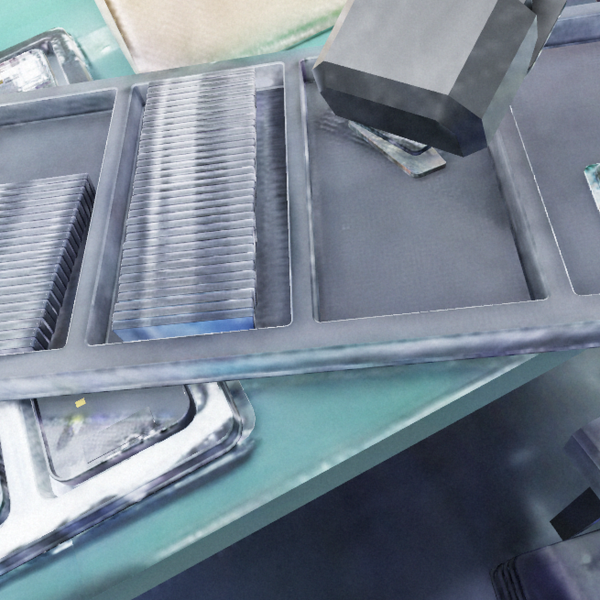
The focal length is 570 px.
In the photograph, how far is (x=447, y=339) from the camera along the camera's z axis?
0.766 feet

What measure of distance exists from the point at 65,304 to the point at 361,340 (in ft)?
0.508

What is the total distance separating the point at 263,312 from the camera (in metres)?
0.269

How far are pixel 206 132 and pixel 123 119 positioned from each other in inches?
2.23

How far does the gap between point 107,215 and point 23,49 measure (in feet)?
0.737

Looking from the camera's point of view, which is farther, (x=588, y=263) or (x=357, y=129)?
(x=357, y=129)

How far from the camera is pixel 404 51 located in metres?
0.173

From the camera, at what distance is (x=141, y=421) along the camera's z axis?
251 millimetres

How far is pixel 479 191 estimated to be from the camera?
293 mm

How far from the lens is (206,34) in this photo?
357 millimetres

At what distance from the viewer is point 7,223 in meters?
0.296

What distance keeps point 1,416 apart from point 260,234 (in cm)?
15.4

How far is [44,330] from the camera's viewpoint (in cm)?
26.3

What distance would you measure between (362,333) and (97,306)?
127 millimetres

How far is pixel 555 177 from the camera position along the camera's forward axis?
0.292 metres

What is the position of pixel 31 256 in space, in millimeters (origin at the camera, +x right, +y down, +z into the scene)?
(-134, -21, 281)

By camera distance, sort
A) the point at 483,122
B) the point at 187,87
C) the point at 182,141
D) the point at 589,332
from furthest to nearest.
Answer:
the point at 187,87 > the point at 182,141 > the point at 589,332 > the point at 483,122

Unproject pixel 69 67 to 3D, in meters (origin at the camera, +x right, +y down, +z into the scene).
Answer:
(-0.165, -0.166, 0.405)

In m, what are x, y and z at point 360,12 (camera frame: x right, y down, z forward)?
(0.019, -0.090, 0.182)

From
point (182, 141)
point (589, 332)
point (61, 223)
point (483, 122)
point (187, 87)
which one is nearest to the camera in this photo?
point (483, 122)

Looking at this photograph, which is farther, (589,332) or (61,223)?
(61,223)

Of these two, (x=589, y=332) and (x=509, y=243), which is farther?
(x=509, y=243)
